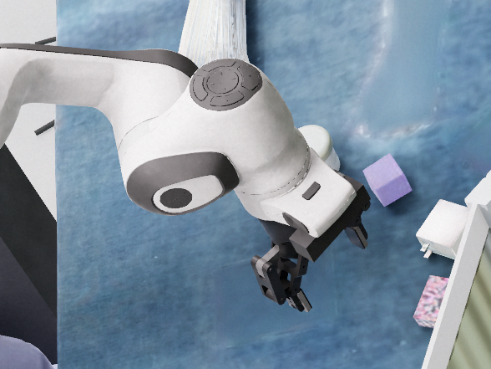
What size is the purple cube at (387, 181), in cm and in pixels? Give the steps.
True size: about 4.9 cm
Opposite edges: (375, 161), (398, 198)
Size in the image = sqrt((398 - 375)^2 + (198 - 161)^2) = 44 px
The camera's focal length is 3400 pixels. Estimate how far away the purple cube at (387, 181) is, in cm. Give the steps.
Depth = focal length * true size / size in the image = 3400 * 4.9 / 44 = 378.6 cm
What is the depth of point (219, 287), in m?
3.839
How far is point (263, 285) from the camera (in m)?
3.532
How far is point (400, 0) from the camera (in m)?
4.009
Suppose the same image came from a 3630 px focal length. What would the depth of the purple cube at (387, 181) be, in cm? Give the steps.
Depth = focal length * true size / size in the image = 3630 * 4.9 / 44 = 404.2 cm
